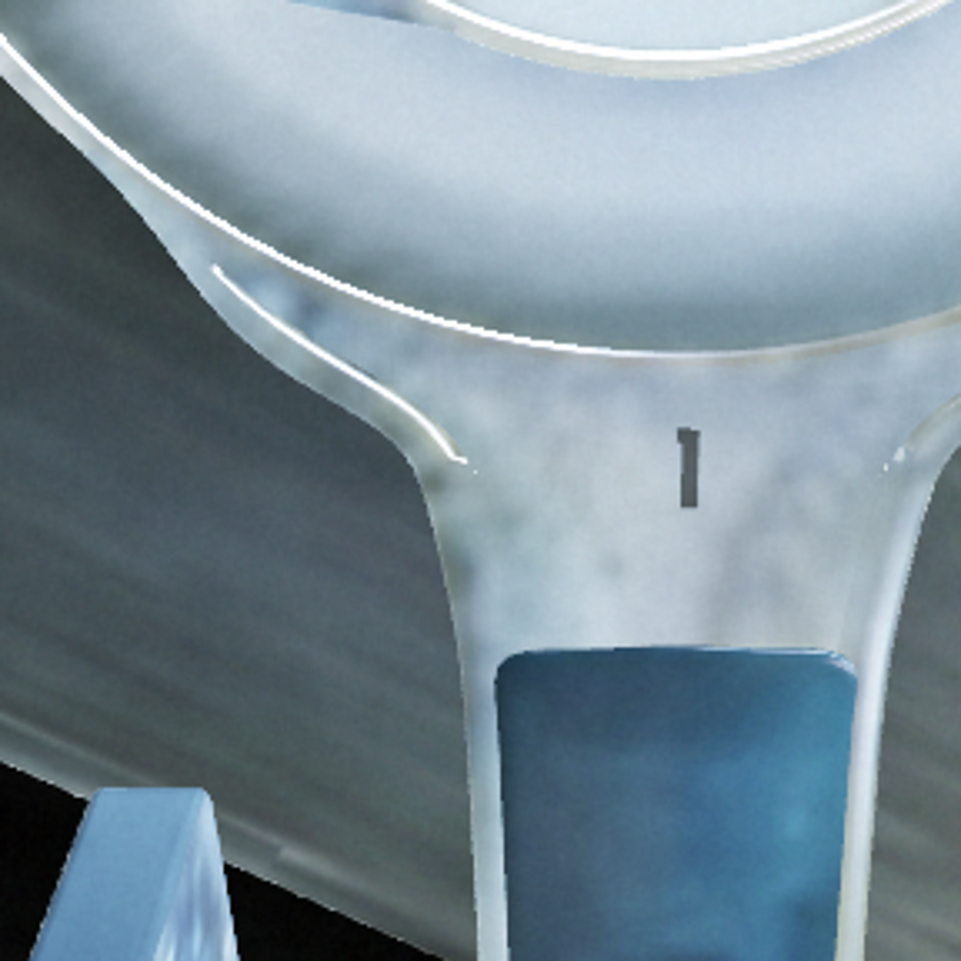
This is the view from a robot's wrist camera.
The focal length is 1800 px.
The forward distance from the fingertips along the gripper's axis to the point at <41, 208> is 4.3 centimeters.
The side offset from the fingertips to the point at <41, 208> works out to 5.0 centimeters to the left.
